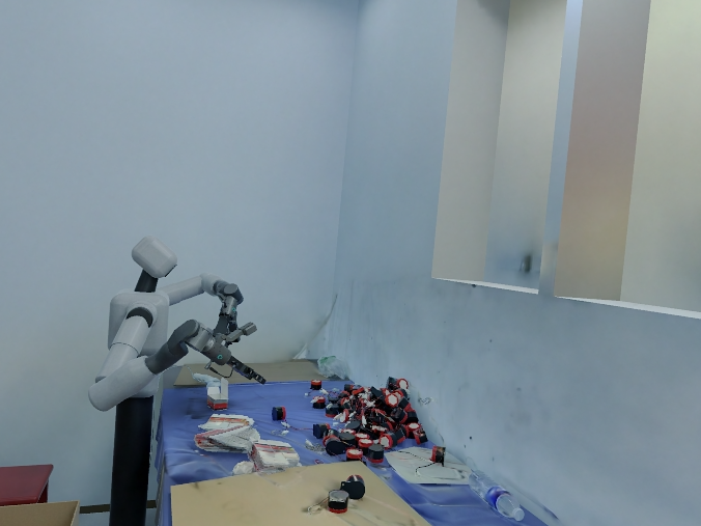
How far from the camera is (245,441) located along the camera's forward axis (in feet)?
5.83

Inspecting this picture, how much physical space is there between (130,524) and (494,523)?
1383 mm

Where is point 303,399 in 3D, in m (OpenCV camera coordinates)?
(-0.212, 0.619, 2.456)

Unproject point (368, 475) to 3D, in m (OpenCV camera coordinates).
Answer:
(0.054, 0.634, 1.616)

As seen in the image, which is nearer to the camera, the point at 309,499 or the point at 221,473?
the point at 309,499

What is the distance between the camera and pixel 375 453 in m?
1.77

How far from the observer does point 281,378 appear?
9.147 ft

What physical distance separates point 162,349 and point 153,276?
48.7cm

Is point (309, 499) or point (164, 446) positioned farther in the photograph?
point (164, 446)

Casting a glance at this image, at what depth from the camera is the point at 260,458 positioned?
160.2 centimetres

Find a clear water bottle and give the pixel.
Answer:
(497, 492)

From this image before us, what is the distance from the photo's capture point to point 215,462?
1.70m

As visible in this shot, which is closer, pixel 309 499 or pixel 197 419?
pixel 309 499

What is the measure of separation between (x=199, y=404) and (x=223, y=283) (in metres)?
0.51

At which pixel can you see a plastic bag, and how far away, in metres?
(334,363), 2.896 metres

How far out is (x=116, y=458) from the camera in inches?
80.41

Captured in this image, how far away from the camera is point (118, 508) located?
2.04m

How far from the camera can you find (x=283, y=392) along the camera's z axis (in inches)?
100.55

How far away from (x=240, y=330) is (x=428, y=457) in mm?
771
